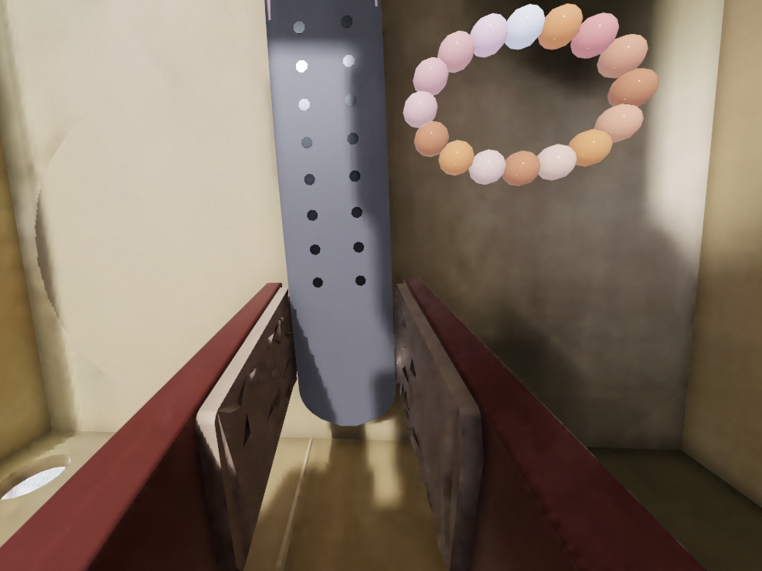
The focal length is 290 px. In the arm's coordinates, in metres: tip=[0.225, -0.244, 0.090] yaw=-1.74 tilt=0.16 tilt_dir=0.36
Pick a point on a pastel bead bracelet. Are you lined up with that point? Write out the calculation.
Pastel bead bracelet: at (623, 121)
Where the gripper would land: (352, 300)
Error right in the image: about 0.068 m
Error up in the image: about 0.047 m
Image right, in the arm's axes = (cos(yaw), sin(yaw)) = (cos(-1.74), sin(-1.74)) = (-0.168, -0.986)
Image up, in the arm's axes = (-sin(yaw), cos(yaw)) = (0.986, -0.168)
Move = error right * image right + error up * image up = 0.068 * (-0.168, -0.986) + 0.047 * (0.986, -0.168) = (0.035, -0.075) m
New position = tip + move = (0.225, -0.244) + (0.035, -0.075) = (0.260, -0.319) m
Length of the move = sqrt(0.035^2 + (-0.075)^2) = 0.083 m
Lined up (within 0.02 m)? 0.083 >= 0.02, so no
